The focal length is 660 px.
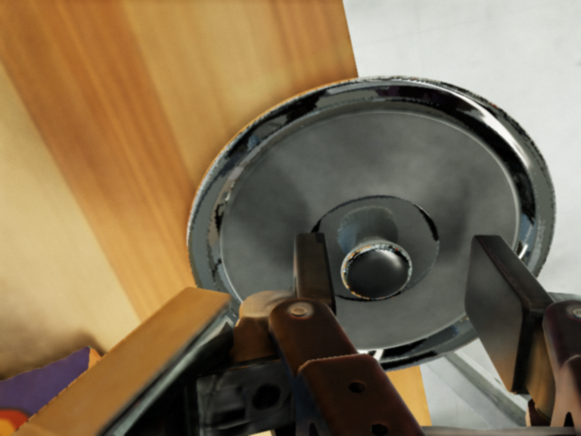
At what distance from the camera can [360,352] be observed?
204mm

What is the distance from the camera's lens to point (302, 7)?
0.471 feet

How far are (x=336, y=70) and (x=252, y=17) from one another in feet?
0.074

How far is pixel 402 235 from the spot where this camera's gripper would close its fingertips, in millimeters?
10

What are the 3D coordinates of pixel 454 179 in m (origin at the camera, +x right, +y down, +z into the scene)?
(0.042, -0.010, 0.168)

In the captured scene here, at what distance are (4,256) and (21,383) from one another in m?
0.040

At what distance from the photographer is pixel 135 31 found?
0.477 ft

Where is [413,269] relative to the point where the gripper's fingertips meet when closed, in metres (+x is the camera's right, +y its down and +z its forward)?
(0.007, 0.003, 0.014)

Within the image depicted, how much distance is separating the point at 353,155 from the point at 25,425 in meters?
0.102

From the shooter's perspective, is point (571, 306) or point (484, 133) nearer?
point (571, 306)

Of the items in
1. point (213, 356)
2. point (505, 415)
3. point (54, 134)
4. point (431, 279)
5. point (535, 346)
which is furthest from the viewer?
point (505, 415)

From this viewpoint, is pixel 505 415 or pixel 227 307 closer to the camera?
pixel 227 307

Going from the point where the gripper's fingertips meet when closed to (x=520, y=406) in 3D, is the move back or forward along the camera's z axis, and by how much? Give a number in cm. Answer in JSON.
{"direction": "forward", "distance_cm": 76.6}

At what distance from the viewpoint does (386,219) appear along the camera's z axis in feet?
0.566

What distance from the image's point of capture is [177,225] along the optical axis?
0.576 ft

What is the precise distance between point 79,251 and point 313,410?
107 mm

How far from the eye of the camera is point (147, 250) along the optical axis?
0.180 metres

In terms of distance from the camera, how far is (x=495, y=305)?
0.482ft

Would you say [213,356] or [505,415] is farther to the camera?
[505,415]

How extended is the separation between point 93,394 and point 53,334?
0.115 metres

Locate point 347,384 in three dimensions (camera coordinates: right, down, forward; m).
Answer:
(0.008, 0.023, 0.093)

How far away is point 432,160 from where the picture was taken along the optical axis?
0.165m

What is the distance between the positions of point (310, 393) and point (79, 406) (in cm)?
3.1

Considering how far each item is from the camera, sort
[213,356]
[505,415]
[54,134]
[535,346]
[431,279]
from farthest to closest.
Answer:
[505,415] > [431,279] > [54,134] > [535,346] > [213,356]

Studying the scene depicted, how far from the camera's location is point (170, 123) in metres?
0.158

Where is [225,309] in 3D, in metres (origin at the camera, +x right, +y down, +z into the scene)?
(-0.011, 0.016, 0.116)

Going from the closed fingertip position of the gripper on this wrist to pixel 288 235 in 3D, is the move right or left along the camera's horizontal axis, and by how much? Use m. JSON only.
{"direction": "left", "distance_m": 0.027}
